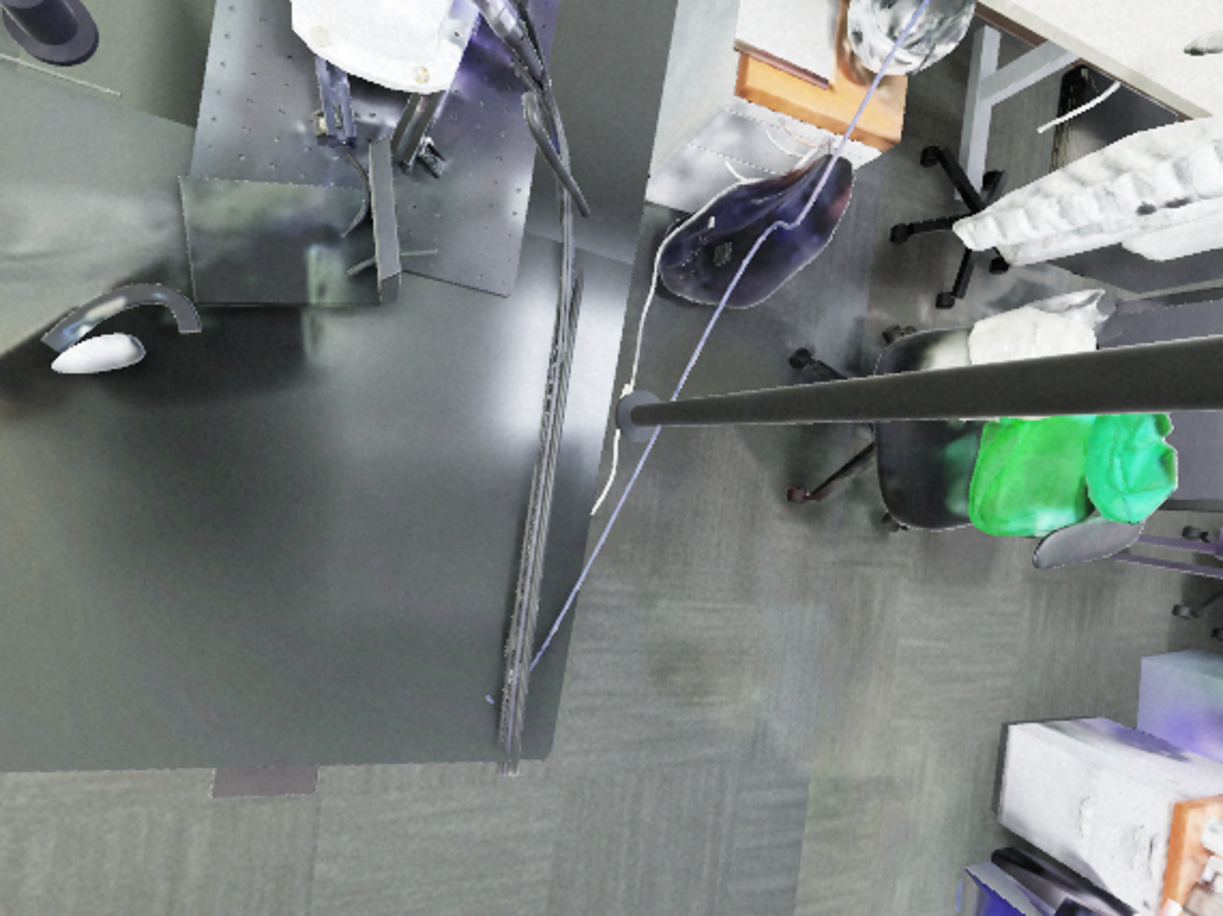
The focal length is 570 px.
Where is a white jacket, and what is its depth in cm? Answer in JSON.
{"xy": [1153, 172], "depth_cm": 104.2}
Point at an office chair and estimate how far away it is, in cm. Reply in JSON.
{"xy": [927, 458], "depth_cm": 133.8}
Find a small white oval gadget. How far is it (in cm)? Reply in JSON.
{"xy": [108, 355], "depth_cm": 47.5}
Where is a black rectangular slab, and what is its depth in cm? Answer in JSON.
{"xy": [252, 269], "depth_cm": 53.1}
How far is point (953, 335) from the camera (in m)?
1.360
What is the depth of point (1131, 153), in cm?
117.6
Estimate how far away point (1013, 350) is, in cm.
129.2
